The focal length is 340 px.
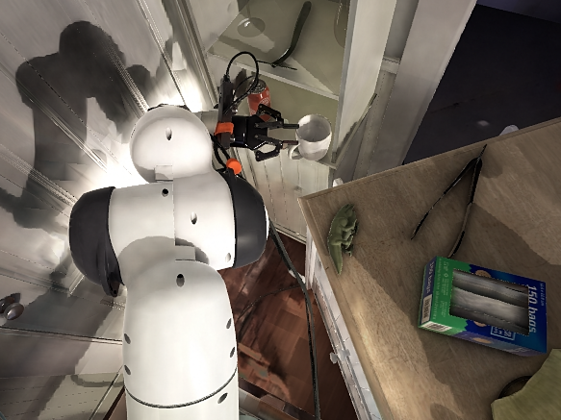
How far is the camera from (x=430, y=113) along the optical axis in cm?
204.1

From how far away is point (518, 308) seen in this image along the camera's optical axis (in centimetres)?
64.1

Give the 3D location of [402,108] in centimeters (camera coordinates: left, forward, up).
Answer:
(-39.0, 110.3, 32.6)

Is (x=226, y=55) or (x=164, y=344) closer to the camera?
(x=164, y=344)

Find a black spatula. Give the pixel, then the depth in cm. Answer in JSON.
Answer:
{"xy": [296, 33], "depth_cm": 78.8}

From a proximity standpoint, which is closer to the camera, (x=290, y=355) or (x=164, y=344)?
(x=164, y=344)

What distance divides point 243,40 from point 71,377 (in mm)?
1208

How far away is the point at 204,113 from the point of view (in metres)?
0.778

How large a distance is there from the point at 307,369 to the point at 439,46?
1308 mm

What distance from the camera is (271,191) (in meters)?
1.360

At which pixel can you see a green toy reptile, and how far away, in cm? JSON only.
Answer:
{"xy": [334, 237], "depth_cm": 75.1}

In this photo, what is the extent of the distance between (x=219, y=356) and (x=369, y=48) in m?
0.690

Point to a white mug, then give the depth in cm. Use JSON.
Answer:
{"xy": [323, 134], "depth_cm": 94.0}

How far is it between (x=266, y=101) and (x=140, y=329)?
787 millimetres

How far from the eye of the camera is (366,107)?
1032mm

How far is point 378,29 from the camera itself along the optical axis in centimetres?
74.6

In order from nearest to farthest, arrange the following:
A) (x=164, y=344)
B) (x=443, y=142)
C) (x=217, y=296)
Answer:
(x=164, y=344) < (x=217, y=296) < (x=443, y=142)

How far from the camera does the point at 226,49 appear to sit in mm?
817

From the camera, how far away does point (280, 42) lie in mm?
813

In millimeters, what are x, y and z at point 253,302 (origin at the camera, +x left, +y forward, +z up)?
(130, 1633, -441)
